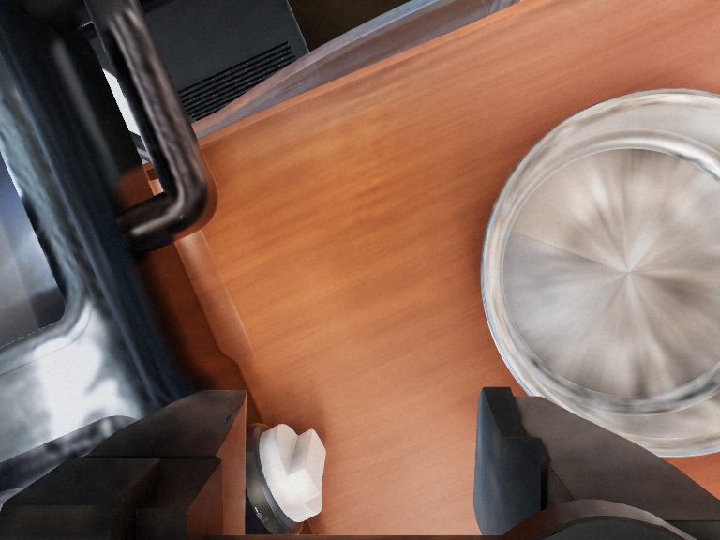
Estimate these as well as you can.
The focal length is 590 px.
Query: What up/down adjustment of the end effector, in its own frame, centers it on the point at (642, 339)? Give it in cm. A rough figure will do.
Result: It's 1 cm up.
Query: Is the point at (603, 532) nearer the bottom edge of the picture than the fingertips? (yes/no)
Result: Yes.
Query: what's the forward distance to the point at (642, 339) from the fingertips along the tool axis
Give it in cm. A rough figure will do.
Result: About 8 cm along the axis.
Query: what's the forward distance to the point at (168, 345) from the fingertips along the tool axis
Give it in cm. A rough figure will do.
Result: About 5 cm along the axis.
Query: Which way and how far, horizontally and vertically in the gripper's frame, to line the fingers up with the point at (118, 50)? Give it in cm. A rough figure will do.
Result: Go 7 cm left and 9 cm up.
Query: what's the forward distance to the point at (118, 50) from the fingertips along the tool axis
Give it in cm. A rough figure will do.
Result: About 6 cm along the axis.
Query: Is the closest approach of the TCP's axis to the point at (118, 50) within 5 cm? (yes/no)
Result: no
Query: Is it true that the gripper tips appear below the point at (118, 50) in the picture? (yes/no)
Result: Yes.
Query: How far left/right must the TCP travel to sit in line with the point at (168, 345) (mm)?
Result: I'd say 53 mm left.
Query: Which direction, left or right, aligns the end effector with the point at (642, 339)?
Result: I'd say right.
